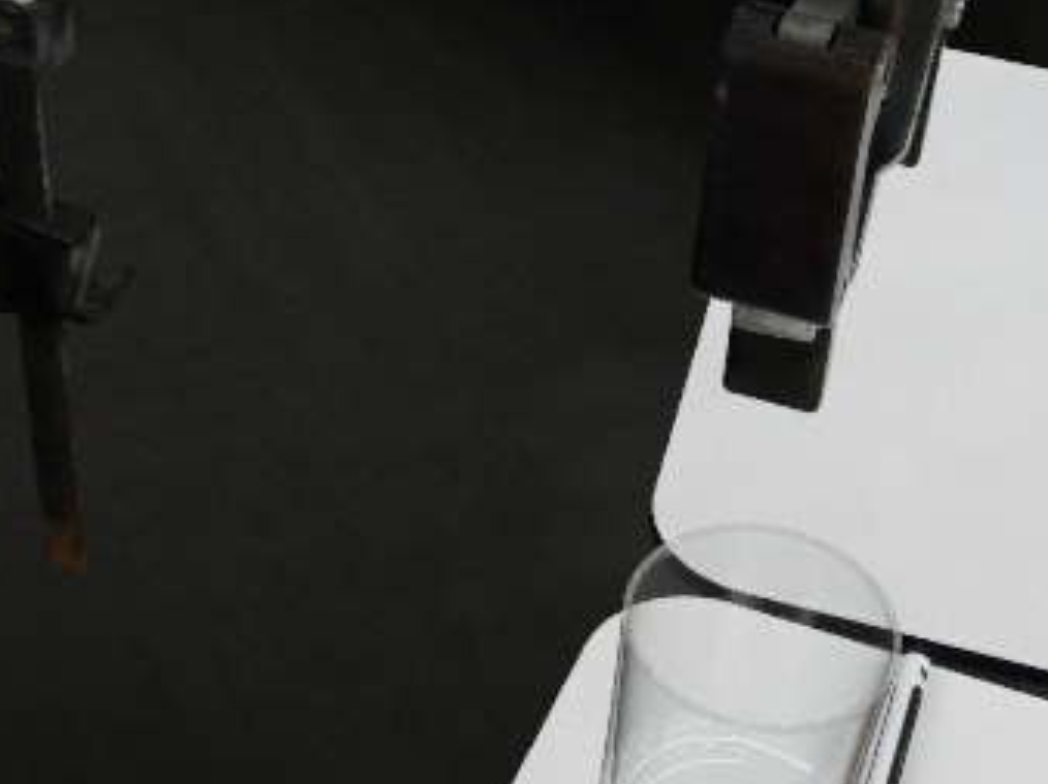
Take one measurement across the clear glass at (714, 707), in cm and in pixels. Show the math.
True size ~ 7.7 cm
Edge pixels: (614, 675), (864, 757)
Size in pixels = sqrt((864 - 614)**2 + (757 - 675)**2) = 263 px
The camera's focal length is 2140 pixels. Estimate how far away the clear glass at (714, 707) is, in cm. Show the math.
Depth = focal length * true size / size in pixels = 2140 * 7.7 / 263 = 62.7 cm
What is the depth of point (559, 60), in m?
2.17
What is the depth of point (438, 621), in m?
1.56
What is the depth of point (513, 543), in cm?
163.4
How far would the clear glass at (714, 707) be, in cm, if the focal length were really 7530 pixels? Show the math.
Depth = focal length * true size / size in pixels = 7530 * 7.7 / 263 = 220.5 cm
